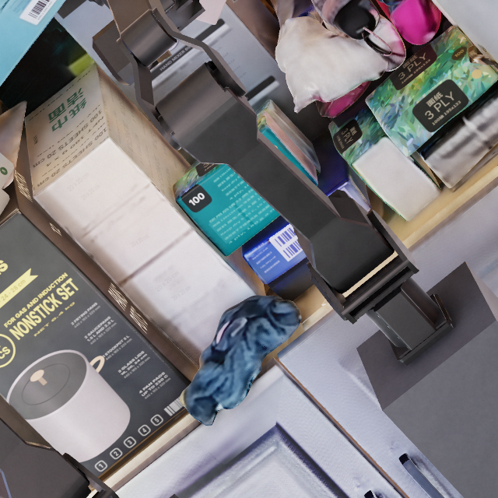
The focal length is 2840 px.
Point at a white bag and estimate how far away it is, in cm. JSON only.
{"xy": [317, 75], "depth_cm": 321.2}
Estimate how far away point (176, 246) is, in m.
3.232
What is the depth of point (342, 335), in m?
3.205
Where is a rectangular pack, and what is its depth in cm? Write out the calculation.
Position in the image: (398, 190)
Opposite edges: (362, 180), (396, 147)
Size in pixels = sqrt((396 - 362)^2 + (180 - 147)^2) = 47 px
Actual size ≈ 5.3 cm
Distance = focal length * actual size / size in pixels = 2840 * 5.3 / 47 = 320.3 cm
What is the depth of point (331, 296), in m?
2.741
